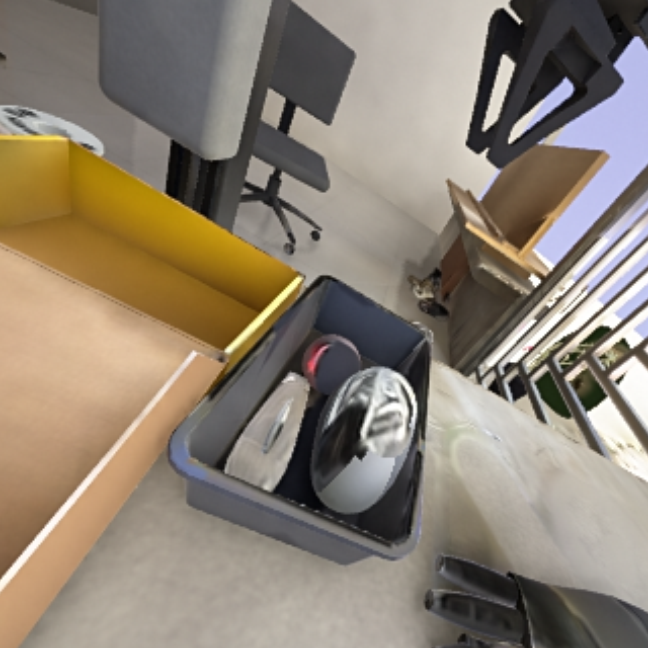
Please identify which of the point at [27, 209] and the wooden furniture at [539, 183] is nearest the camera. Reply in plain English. The point at [27, 209] is nearer the lens.
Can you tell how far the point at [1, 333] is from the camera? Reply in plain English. It's roughly 164 millimetres from the lens.
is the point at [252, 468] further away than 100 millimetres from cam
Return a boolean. true
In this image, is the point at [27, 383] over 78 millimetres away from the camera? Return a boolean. true
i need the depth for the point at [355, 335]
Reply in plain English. Roughly 306 millimetres.
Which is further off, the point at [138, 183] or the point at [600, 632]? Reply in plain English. It's the point at [138, 183].
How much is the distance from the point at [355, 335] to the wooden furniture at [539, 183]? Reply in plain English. My estimate is 1500 millimetres.
